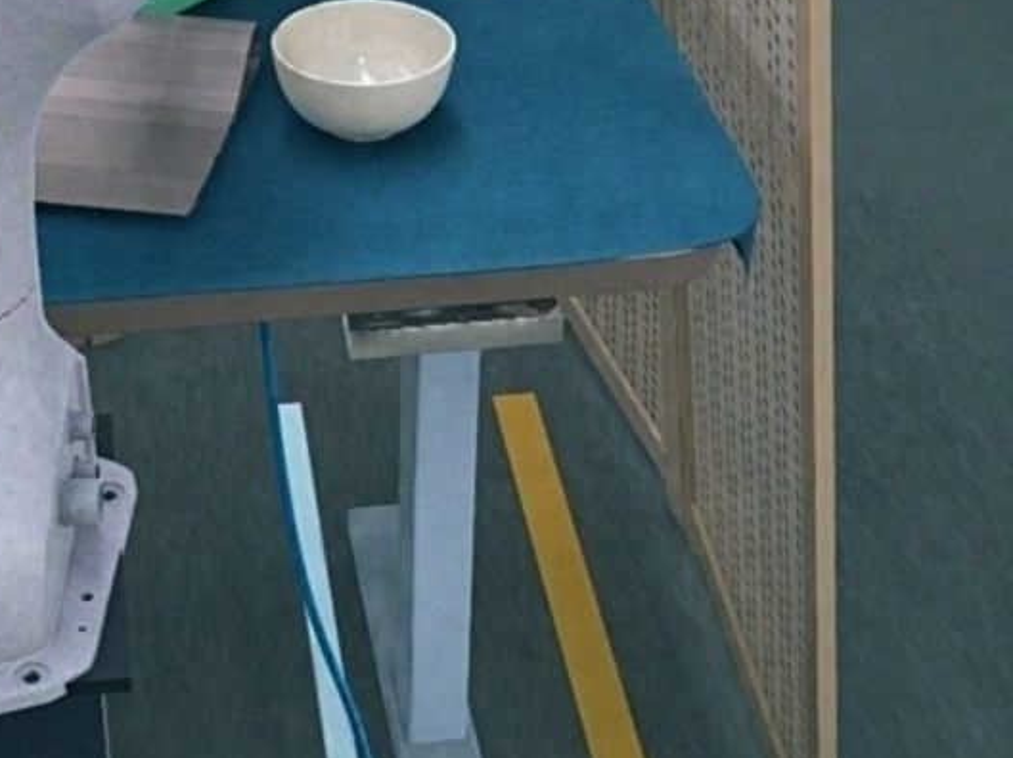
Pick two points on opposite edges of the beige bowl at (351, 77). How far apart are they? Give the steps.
Real size ≈ 11.0 cm
Edges: (276, 69), (451, 69)
Apparent size = 451 − 276 = 175 px
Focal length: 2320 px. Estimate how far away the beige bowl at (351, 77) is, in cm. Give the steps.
Distance = focal length × real size / apparent size = 2320 × 11.0 / 175 = 145.8 cm
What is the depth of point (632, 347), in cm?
235.7
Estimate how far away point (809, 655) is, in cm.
176.9
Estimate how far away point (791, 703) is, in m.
1.90
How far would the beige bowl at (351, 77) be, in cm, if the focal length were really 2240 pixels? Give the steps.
Distance = focal length × real size / apparent size = 2240 × 11.0 / 175 = 140.8 cm
